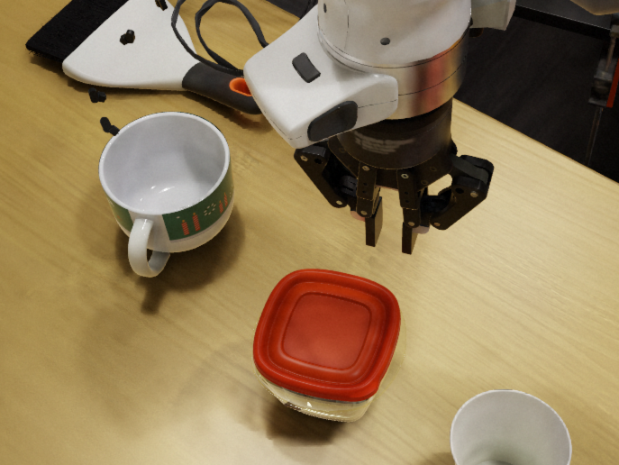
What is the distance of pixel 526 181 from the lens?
42.29 inches

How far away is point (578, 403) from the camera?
935 millimetres

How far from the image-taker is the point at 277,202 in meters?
1.08

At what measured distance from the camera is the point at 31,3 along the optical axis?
126.2 centimetres

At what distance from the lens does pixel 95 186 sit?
3.612 feet

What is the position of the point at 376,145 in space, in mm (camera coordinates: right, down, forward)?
(41, -53, 673)

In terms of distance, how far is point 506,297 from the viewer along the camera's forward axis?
99.9 cm

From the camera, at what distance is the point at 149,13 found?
1.21 m

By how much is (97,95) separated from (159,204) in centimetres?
36.6

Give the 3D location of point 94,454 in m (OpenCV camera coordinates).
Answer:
(-0.183, 0.189, 0.932)

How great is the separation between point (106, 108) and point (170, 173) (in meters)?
0.13

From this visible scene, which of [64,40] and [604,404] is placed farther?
[64,40]

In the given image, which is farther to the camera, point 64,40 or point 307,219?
point 64,40

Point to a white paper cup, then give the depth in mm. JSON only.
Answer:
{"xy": [500, 449], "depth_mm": 888}

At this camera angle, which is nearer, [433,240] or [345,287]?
[345,287]

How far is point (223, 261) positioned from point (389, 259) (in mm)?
157

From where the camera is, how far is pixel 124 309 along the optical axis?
3.329ft

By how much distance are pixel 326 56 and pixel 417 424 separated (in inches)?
16.15
